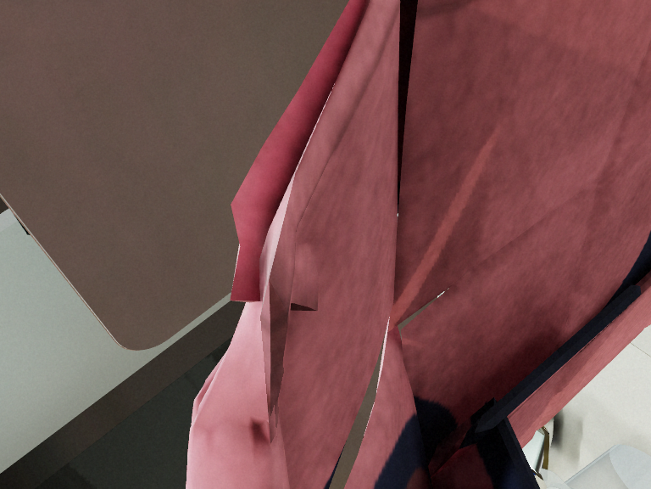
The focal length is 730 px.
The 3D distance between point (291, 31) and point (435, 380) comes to 391mm.
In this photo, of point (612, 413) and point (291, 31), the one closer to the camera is point (291, 31).
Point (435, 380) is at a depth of 194mm.
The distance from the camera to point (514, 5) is 119mm.
